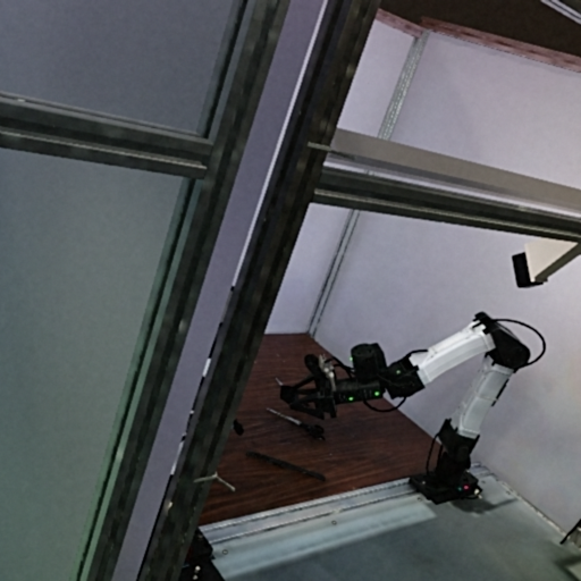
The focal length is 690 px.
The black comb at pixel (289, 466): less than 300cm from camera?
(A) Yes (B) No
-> A
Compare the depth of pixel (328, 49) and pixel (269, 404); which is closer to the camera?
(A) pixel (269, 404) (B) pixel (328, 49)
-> B
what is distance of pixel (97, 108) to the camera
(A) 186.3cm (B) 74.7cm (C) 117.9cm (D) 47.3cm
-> B
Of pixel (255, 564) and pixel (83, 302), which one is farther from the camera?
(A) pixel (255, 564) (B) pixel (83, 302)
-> A
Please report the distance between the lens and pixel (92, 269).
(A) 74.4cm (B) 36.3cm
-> A
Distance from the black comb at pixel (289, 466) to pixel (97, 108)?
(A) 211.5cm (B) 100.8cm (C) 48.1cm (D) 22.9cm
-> B
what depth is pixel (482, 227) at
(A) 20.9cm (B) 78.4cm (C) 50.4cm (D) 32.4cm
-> B
